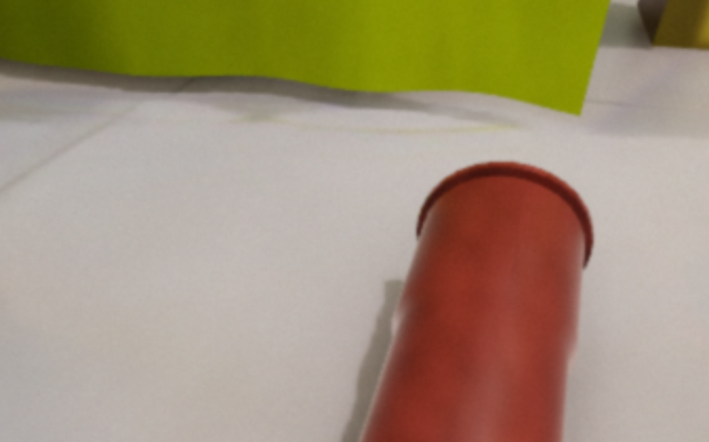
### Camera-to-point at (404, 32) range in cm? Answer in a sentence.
The distance from the camera to the point at (404, 32) comes out to 24 centimeters.

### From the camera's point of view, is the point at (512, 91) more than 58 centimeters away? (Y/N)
N

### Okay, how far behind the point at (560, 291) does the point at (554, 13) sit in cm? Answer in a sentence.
The distance from the camera to the point at (554, 13) exceeds that to the point at (560, 291) by 12 centimeters.

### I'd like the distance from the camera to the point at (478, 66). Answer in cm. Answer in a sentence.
The camera is separated from the point at (478, 66) by 25 centimeters.

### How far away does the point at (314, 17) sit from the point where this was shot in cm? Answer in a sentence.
From the lens, the point at (314, 17) is about 25 centimeters away.

